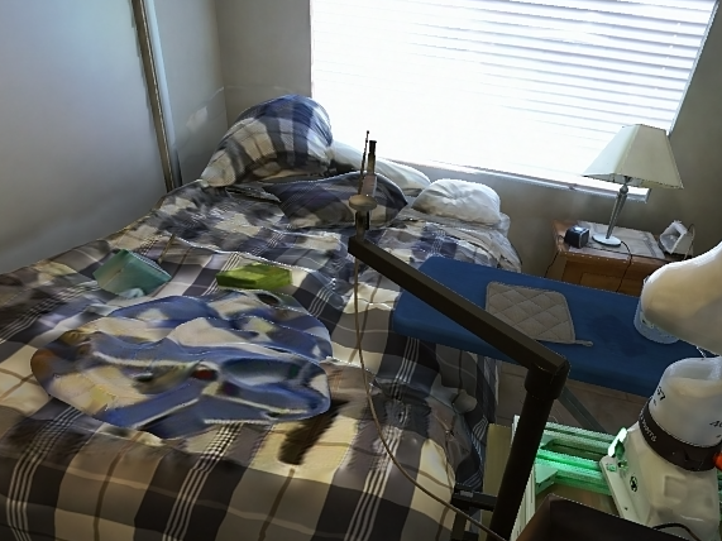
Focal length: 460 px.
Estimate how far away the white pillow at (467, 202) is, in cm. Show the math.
Real span: about 36.3 cm
Opposite edges: (421, 192), (499, 209)
Span in pixels = sqrt((499 - 421)^2 + (209 - 192)^2) = 80 px
Depth = focal length * real span / span in pixels = 460 * 36.3 / 80 = 208.7 cm
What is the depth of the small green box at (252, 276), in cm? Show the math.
Real span: about 20.8 cm
Opposite edges: (215, 276), (291, 276)
Span in pixels = 291 - 215 = 76 px
Depth = focal length * real span / span in pixels = 460 * 20.8 / 76 = 125.9 cm
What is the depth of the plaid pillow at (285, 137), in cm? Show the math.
Real span: about 52.6 cm
Opposite edges: (217, 144), (332, 133)
Span in pixels = sqrt((332 - 217)^2 + (144 - 133)^2) = 116 px
Depth = focal length * real span / span in pixels = 460 * 52.6 / 116 = 208.6 cm
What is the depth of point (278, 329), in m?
1.181
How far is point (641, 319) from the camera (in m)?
1.083
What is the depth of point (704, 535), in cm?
69.0
